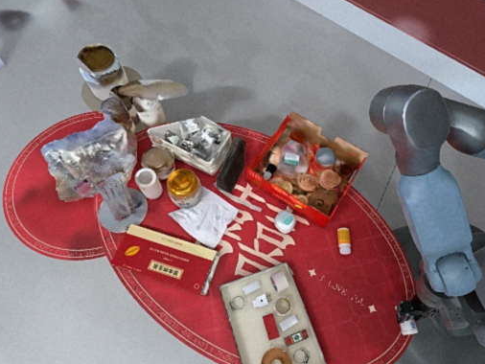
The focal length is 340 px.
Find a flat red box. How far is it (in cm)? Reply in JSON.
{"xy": [187, 267], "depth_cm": 98.8}
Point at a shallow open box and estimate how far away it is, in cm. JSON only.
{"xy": [248, 346], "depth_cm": 92.2}
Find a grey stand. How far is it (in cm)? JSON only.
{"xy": [130, 206], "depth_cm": 97.8}
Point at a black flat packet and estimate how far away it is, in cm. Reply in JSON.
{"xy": [228, 174], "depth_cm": 108.0}
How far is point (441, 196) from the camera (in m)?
0.604
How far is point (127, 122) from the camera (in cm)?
120.6
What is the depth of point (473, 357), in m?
1.087
